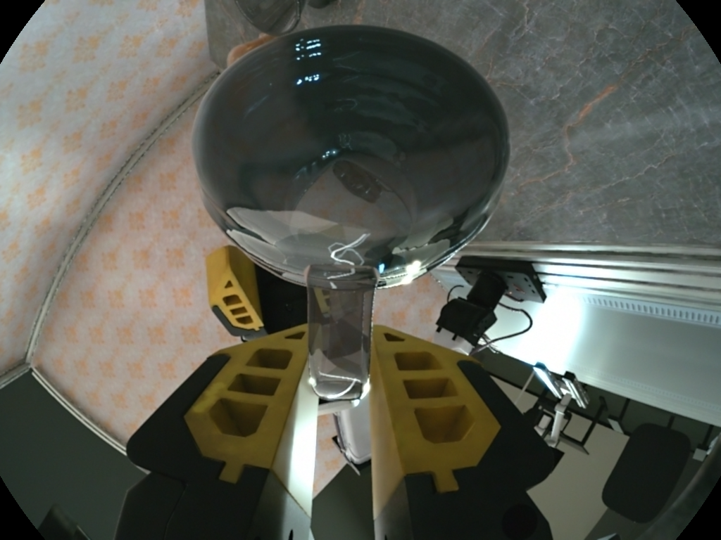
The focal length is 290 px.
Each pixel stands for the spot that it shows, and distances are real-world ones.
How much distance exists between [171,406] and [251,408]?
1.6 centimetres

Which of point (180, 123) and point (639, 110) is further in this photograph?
point (180, 123)

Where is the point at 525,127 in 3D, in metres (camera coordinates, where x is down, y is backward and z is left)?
(-0.150, -0.240, -0.174)

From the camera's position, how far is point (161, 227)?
0.565m

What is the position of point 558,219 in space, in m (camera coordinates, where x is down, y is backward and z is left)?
(-0.066, -0.310, -0.261)

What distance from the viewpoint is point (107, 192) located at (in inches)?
18.71

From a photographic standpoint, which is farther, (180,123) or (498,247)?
(180,123)

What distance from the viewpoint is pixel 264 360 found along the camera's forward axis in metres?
0.073

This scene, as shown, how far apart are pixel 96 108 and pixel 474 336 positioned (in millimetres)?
805

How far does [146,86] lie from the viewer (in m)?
0.381

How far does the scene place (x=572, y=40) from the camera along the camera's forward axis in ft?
0.420

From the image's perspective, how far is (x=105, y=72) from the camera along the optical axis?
0.253 metres

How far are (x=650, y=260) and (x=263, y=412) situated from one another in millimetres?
427

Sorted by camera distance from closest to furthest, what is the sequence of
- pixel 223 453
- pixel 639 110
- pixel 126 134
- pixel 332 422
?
pixel 223 453 → pixel 639 110 → pixel 126 134 → pixel 332 422

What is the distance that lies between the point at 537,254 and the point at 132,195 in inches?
34.49

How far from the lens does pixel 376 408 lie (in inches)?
2.70

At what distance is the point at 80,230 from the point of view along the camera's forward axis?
0.458 meters
